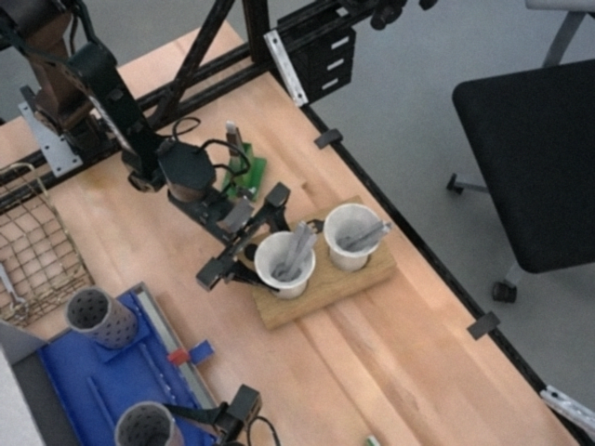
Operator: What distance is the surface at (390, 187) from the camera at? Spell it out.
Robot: One thousand eight hundred nineteen millimetres.
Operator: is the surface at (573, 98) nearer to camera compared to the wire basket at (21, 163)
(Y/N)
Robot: N.
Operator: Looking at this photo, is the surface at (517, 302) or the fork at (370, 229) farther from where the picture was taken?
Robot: The surface at (517, 302).
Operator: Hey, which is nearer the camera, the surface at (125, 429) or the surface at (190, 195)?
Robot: The surface at (125, 429).
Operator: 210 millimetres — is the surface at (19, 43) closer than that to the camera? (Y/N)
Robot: N.
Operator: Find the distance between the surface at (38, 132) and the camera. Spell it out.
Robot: Nine hundred eight millimetres.
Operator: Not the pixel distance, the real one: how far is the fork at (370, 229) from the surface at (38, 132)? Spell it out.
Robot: Six hundred forty millimetres.
